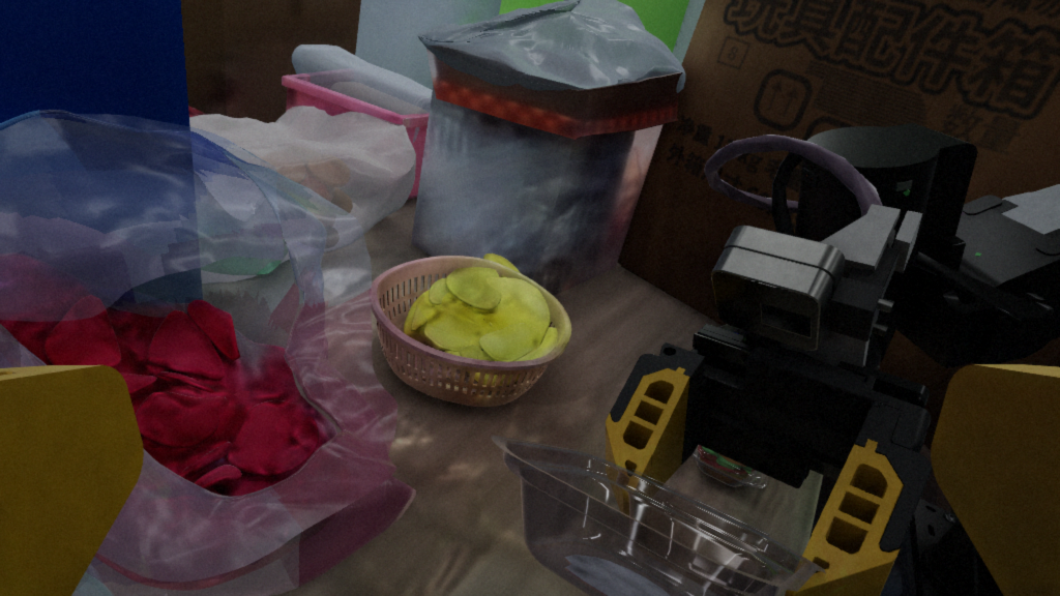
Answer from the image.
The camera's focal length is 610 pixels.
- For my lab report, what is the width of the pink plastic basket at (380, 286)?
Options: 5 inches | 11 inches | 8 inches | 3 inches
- 8 inches
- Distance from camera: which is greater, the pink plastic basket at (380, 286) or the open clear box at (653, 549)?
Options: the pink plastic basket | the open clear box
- the pink plastic basket
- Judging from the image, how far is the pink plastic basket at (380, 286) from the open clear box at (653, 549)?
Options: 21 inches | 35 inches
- 21 inches
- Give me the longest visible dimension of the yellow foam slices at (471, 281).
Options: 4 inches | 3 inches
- 4 inches
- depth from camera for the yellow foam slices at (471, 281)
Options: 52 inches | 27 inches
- 27 inches
